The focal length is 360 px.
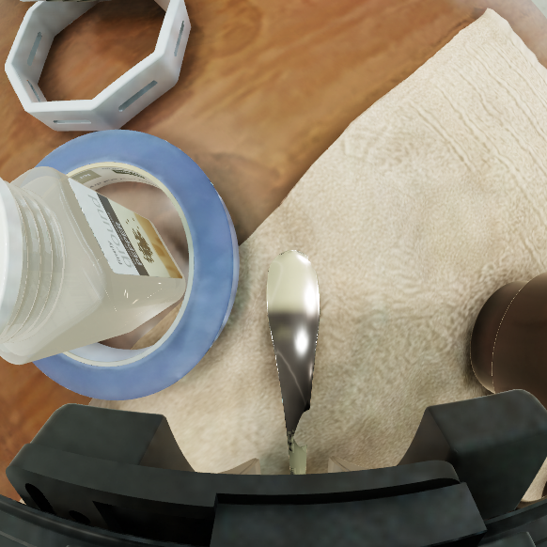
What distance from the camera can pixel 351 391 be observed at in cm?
13.9

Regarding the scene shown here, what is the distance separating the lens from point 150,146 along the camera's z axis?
124 mm

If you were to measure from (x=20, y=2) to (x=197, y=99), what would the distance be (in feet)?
0.531

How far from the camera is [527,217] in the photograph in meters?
0.151

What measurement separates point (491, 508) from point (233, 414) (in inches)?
4.76

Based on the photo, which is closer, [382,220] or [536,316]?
[536,316]

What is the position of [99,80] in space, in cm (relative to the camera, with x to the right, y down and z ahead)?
(-8.9, -9.7, 14.6)

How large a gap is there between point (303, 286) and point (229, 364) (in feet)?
0.151

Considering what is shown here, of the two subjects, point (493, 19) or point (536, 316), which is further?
point (493, 19)

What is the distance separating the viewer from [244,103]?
0.492 feet

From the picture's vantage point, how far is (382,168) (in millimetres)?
143

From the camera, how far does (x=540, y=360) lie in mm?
95

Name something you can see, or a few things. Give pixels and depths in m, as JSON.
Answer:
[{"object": "clear shaker jar", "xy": [49, 291], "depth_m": 0.065}, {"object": "spoon", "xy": [296, 366], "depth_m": 0.143}]

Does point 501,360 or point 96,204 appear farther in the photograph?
point 501,360

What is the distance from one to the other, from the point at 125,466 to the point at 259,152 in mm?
138

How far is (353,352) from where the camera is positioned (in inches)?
5.50

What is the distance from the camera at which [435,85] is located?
0.482 feet

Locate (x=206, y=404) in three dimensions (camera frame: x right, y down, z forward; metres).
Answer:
(-0.030, 0.059, 0.149)
